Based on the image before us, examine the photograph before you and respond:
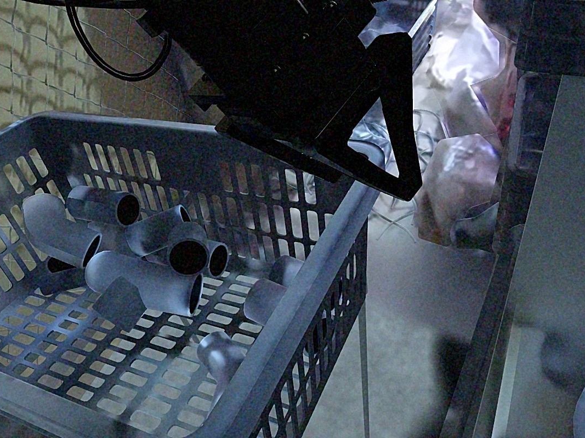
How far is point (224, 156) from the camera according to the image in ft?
1.671

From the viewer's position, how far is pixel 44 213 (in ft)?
1.852

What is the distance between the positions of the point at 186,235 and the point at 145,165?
0.385 feet

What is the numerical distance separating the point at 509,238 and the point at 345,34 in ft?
1.658

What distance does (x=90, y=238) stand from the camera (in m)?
0.562

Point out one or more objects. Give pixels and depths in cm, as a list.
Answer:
- grey plastic basket (20, 414): 27.2 cm
- fitting (179, 294): 50.3 cm

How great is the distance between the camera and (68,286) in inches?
22.98

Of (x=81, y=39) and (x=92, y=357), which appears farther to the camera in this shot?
(x=92, y=357)

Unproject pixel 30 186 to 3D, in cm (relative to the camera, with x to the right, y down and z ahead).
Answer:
(-31.0, -3.8, 60.1)

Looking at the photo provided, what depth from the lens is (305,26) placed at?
0.219m

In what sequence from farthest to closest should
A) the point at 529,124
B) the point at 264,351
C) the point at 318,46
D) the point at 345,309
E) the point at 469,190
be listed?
the point at 469,190 → the point at 529,124 → the point at 345,309 → the point at 264,351 → the point at 318,46

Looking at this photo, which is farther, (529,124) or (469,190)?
(469,190)

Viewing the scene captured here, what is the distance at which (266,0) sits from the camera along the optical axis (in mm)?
211

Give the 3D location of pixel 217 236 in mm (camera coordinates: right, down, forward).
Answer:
(-86, 20, 580)

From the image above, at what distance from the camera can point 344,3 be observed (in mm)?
206

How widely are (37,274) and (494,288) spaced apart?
55.2 centimetres

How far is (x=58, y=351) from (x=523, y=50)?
0.606 m

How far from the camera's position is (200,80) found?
0.919 ft
